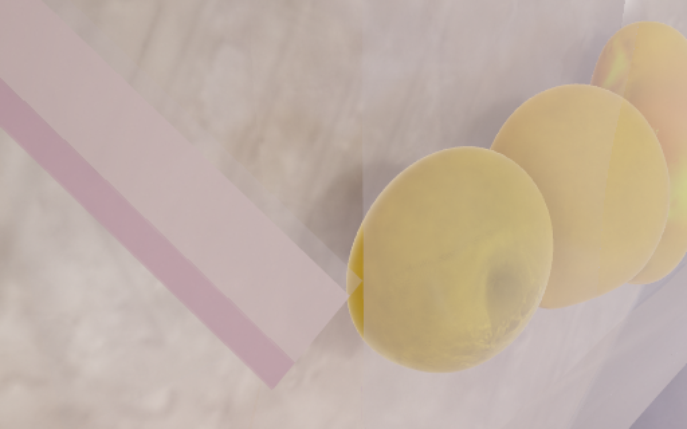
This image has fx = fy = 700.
Operator: Is pixel (11,343) nearer the camera than pixel (674,381), or is it the reverse? Reply in plain English.
Robot: When pixel (11,343) and pixel (674,381) are compared by distance to the camera, the closer is pixel (11,343).
Operator: Which lies at the greater depth: pixel (651,418) or pixel (2,247)? Reply in plain English.
Robot: Of pixel (651,418) and pixel (2,247), the one farther from the camera is pixel (651,418).
Operator: How do pixel (40,422) and pixel (663,424) compare, which is closer to the camera? Reply in plain English.
Robot: In the depth comparison of pixel (40,422) and pixel (663,424), the closer one is pixel (40,422).
